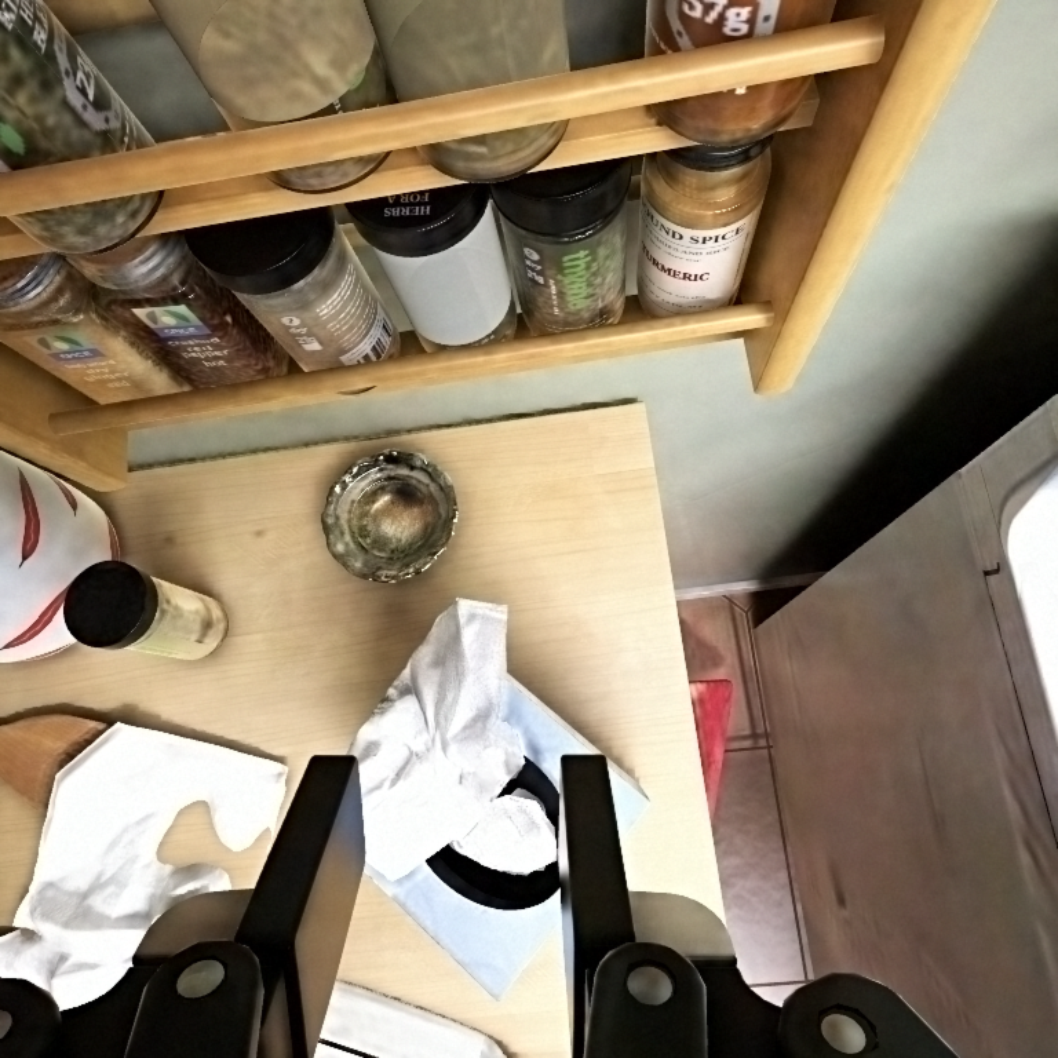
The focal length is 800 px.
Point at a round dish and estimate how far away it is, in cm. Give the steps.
Location: (378, 514)
Edges: (341, 564), (439, 467)
Apparent size = sqrt((439 - 341)^2 + (564 - 467)^2) = 138 px
Actual size ≈ 9.2 cm
Depth = focal length * actual size / apparent size = 800 * 9.2 / 138 = 53.3 cm
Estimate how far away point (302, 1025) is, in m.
0.096
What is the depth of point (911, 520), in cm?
65.5
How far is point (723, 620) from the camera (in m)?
1.430
